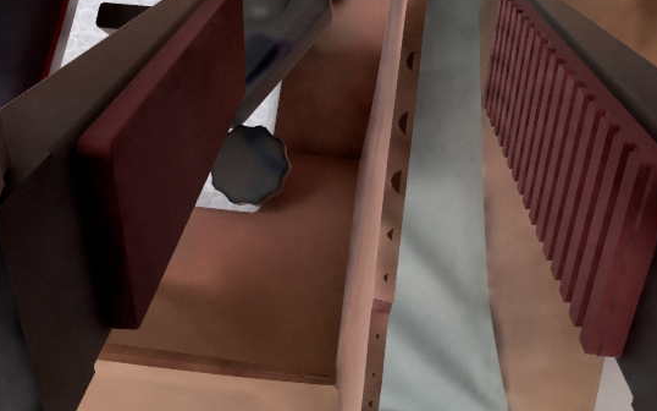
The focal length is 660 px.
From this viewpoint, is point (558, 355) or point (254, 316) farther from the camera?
point (558, 355)

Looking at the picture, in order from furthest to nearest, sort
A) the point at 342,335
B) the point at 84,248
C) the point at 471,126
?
1. the point at 471,126
2. the point at 342,335
3. the point at 84,248

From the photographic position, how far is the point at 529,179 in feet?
0.296

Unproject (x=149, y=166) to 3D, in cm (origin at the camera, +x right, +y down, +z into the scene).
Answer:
(-1.8, -0.4, 6.9)

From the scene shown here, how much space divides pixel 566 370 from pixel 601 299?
31.8 cm

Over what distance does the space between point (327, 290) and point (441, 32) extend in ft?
0.402

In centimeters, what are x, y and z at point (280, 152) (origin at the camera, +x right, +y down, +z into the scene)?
(-1.7, -1.9, 23.8)

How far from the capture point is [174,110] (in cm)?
7.7

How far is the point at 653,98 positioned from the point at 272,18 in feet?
0.591

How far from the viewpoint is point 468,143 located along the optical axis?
29.1 cm

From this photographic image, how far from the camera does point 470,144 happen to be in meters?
0.291

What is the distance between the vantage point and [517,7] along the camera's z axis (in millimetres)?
103

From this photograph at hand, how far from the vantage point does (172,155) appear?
0.253ft

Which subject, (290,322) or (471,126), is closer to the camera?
(290,322)

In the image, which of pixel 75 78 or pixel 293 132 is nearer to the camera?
pixel 75 78

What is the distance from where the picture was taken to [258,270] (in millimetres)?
216

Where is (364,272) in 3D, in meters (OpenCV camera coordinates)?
(0.008, 0.015, 0.154)

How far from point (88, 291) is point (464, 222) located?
0.262m

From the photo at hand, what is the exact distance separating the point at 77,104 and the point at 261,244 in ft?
0.554

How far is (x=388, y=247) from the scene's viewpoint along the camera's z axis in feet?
0.349

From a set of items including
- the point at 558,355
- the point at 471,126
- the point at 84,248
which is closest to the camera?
the point at 84,248

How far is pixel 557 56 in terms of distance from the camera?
82 mm

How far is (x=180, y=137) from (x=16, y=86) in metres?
0.157
